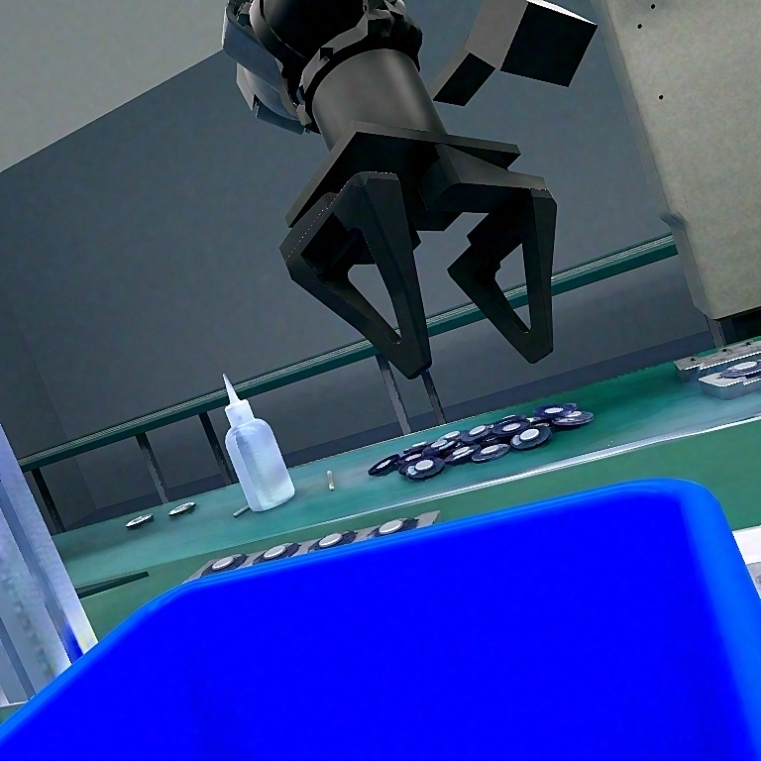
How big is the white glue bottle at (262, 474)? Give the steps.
Real span ~ 9.3 cm
Opposite edges: (243, 424), (275, 506)
Apparent span = sqrt((275 - 243)**2 + (506 - 424)**2) = 88 px
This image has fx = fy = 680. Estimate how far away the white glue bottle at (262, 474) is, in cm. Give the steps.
Distance = focal length * real span / apparent span = 680 * 9.3 / 88 = 71.9 cm
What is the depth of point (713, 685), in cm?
16.4
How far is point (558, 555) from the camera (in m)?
0.176
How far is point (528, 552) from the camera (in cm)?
17.9
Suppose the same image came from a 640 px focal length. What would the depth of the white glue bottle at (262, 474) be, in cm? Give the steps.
Distance = focal length * real span / apparent span = 640 * 9.3 / 88 = 67.6 cm
